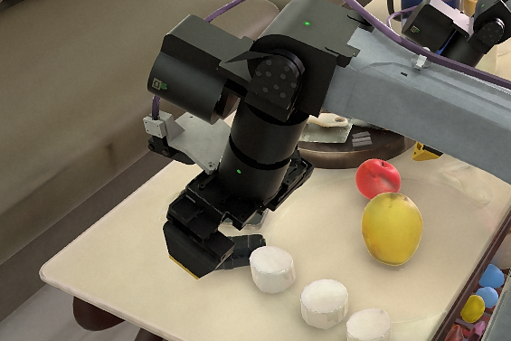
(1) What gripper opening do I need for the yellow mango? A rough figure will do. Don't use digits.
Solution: four inches
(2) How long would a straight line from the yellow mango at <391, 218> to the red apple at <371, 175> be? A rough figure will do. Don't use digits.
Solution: five inches
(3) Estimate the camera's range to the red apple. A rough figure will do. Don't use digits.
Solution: forty-seven inches
